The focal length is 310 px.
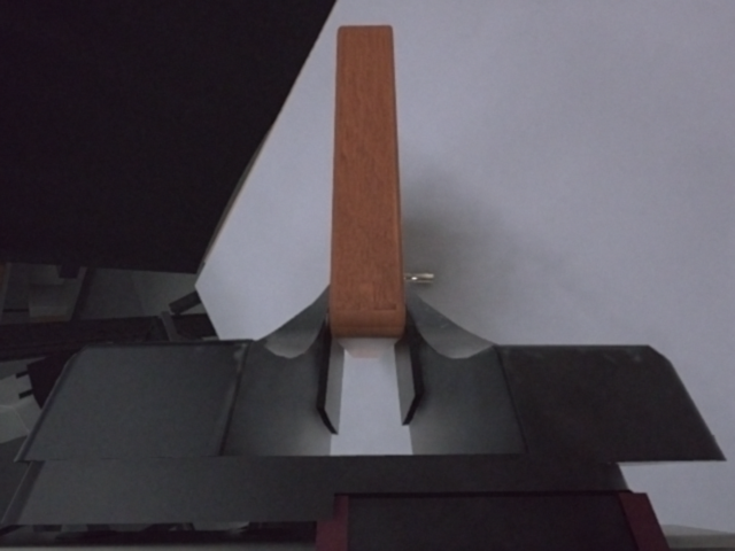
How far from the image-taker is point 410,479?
1.14 inches

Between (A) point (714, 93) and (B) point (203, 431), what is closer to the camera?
(B) point (203, 431)

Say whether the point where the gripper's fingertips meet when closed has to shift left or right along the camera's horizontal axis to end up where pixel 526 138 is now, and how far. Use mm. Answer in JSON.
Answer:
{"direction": "right", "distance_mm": 108}

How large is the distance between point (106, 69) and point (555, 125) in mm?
1275

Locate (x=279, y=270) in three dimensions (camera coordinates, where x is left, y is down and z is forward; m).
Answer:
(0.101, -0.006, 0.357)

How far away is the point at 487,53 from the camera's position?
0.748ft

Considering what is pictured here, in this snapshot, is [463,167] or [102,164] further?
[102,164]

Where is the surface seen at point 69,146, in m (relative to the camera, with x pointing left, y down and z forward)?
(0.981, -0.425, 1.022)

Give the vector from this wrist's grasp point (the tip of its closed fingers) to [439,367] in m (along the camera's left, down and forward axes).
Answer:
(-0.015, 0.020, -0.080)

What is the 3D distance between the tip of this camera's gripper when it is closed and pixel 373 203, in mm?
55

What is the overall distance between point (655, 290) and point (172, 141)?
144.9cm

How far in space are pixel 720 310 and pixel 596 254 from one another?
0.06m

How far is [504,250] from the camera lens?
216mm

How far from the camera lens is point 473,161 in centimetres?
23.1

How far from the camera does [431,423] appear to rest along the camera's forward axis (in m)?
0.08

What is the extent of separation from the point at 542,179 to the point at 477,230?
0.168 ft

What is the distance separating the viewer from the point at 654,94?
0.17 metres

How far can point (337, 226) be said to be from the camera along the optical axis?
9.2cm

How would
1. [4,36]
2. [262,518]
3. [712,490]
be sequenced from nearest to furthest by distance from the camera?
[262,518]
[712,490]
[4,36]

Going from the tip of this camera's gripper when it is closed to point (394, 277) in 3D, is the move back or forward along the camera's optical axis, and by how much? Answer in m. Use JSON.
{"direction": "back", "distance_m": 0.058}

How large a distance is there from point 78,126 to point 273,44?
691mm

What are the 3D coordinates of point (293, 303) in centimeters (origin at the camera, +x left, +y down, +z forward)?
(8.1, 3.1, 34.1)

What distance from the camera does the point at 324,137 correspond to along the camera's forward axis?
0.32 meters

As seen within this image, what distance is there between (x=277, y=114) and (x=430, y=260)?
4.303ft

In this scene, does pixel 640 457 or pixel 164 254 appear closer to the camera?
pixel 640 457

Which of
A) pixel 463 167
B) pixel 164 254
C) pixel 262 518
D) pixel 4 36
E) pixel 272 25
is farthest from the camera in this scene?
pixel 164 254

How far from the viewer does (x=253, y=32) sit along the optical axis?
101.0cm
